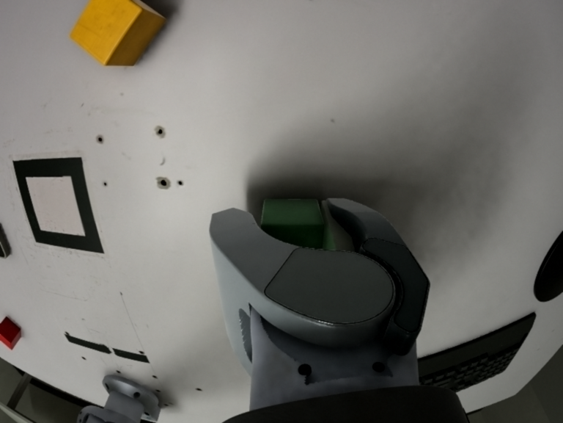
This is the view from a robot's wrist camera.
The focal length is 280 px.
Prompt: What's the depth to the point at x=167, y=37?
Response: 15.4 cm

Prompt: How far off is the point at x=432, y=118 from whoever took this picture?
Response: 17.9 cm

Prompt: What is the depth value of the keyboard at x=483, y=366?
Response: 33.1 cm

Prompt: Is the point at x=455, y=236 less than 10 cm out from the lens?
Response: No

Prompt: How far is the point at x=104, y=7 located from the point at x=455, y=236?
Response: 32.5 cm

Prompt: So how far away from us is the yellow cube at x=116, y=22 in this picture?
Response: 11.5 cm

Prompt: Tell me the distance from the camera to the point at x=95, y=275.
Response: 24.8 cm

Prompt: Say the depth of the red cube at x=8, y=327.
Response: 29.8 cm

